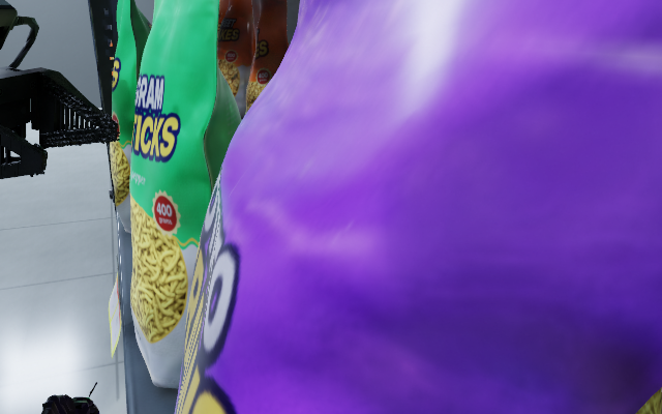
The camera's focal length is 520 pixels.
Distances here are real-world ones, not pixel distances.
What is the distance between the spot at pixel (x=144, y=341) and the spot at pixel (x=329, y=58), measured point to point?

About 33.6 centimetres, straight-line.

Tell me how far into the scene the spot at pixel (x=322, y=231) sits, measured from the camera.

I'd estimate 6.4 centimetres.

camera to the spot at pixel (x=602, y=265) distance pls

The depth is 3.6 centimetres.

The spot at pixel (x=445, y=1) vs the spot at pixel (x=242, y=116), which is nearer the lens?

It's the spot at pixel (x=445, y=1).

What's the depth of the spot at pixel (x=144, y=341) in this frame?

37.7 centimetres from the camera.

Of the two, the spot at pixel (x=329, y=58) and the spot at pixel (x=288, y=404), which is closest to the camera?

The spot at pixel (x=288, y=404) is in front.

